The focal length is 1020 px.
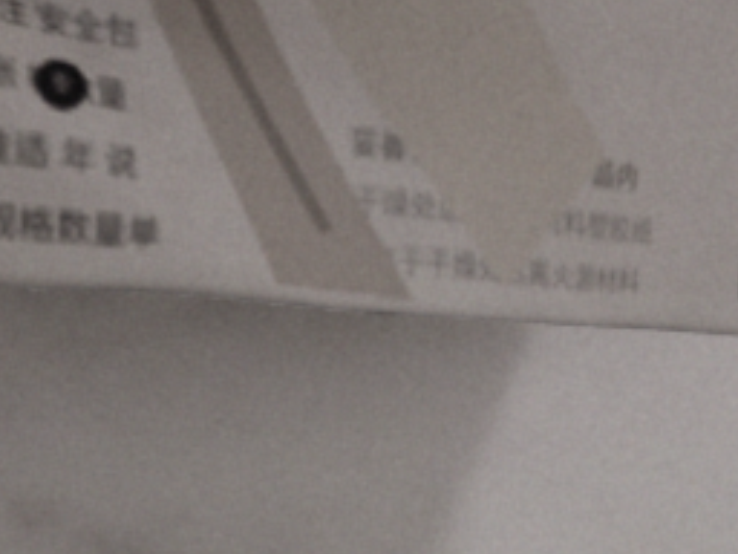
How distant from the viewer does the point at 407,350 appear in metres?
0.173

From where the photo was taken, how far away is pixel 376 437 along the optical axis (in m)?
0.171

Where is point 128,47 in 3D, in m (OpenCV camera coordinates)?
(-0.020, -0.019, 0.086)

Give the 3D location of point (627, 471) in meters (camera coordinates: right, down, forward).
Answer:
(0.049, 0.038, 0.195)

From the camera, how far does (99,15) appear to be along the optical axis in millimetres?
85

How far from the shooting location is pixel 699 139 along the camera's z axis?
10.6cm

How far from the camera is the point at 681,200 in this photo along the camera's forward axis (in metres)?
0.106

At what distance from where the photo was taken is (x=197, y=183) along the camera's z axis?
0.085m

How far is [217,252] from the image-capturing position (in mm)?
84

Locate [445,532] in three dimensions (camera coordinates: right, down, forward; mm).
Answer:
(13, 45, 177)

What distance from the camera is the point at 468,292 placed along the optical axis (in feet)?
0.311

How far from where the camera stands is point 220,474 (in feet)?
0.521
